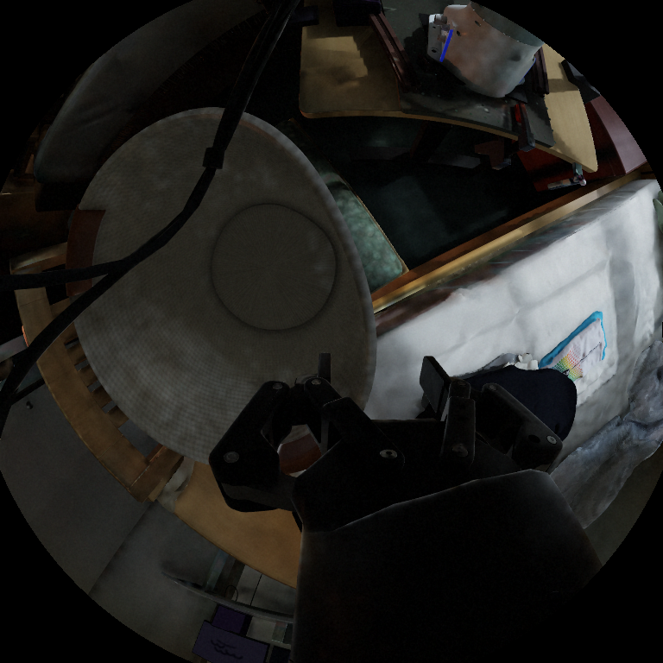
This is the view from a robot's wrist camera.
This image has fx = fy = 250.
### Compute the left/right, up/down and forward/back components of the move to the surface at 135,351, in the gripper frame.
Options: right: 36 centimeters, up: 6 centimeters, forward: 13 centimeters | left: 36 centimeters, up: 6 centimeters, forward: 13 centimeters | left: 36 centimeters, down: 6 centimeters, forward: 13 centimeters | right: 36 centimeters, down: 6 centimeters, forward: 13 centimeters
left: 36 centimeters, down: 6 centimeters, forward: 13 centimeters

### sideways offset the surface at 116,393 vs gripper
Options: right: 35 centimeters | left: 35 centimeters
left: 35 centimeters

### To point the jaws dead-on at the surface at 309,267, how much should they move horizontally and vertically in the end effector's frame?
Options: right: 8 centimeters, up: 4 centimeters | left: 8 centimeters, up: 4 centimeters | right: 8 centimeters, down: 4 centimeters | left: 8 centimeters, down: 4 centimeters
left: 8 centimeters, up: 4 centimeters

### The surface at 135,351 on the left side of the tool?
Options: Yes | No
Yes

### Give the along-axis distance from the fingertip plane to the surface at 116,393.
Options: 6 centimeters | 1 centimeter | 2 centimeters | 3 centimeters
6 centimeters

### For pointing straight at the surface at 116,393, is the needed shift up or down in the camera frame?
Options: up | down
down

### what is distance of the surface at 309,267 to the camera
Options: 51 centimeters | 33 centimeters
51 centimeters

